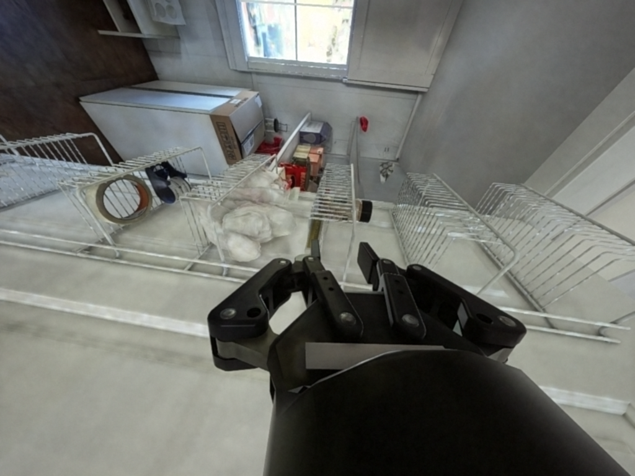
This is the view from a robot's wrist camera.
I want to know how far the cardboard box at x=232, y=126 is from the camera.
=> around 973mm
Which of the spot at pixel x=375, y=39 and the spot at pixel x=409, y=302 is at the front, depth-wise?
=> the spot at pixel x=409, y=302
Tell me how far into the scene the purple box at x=315, y=136 sits, measured from the camera.
=> around 1173mm
Estimate how far from the lens the spot at pixel x=262, y=437 is.
=> around 170mm
Next, the distance between the spot at pixel x=234, y=416 and the cardboard box at x=232, y=126.
=> around 1165mm
Give the depth of the spot at pixel x=430, y=59 relative to the camera.
=> around 1091mm
